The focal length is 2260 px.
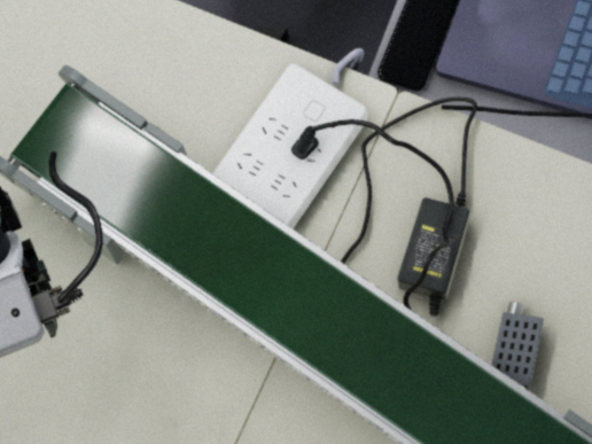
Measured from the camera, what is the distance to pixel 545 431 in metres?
1.90

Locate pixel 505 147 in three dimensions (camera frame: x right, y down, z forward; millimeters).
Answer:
(188, -67, 2030)

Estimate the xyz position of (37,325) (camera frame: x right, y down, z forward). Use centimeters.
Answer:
(-19.2, 7.7, 168.4)

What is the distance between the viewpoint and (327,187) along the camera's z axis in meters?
2.03

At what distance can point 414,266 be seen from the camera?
197.5cm

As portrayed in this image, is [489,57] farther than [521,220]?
Yes

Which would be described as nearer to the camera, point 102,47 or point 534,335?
point 534,335

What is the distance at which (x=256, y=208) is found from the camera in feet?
6.45

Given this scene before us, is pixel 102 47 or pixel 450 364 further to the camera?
pixel 102 47

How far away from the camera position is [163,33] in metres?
2.08

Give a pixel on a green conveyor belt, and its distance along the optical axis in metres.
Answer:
(281, 298), 1.942 metres

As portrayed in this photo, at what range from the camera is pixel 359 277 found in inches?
76.50

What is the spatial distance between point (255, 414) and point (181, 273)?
14.1 centimetres

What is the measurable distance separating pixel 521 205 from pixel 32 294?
18.86 inches

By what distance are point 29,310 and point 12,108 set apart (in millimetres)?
428

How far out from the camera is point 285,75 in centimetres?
203.6

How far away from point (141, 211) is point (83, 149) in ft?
0.26

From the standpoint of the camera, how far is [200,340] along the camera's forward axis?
2003 millimetres

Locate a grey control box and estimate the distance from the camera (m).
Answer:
[514, 336], 1.951 m
